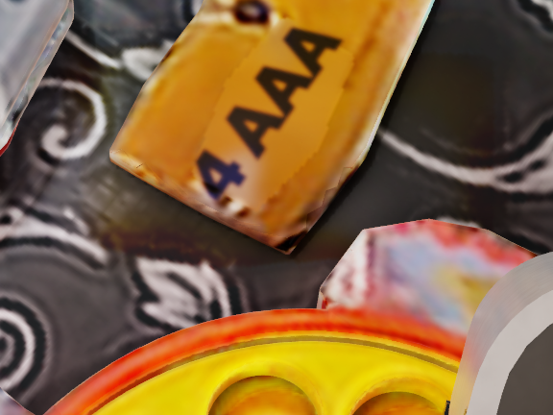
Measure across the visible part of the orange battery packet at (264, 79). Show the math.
Real size ≈ 4.5 cm
Opposite edges: (180, 35), (374, 136)
Size in pixels = √((374 - 180)² + (136 - 35)²) = 219 px
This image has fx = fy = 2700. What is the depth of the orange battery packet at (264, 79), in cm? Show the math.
Depth = focal length × real size / size in pixels = 2700 × 4.5 / 219 = 55.5 cm
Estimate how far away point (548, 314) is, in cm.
33.3
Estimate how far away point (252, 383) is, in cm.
52.9
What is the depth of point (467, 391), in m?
0.35
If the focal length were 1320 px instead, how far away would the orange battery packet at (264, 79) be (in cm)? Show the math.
Depth = focal length × real size / size in pixels = 1320 × 4.5 / 219 = 27.1 cm
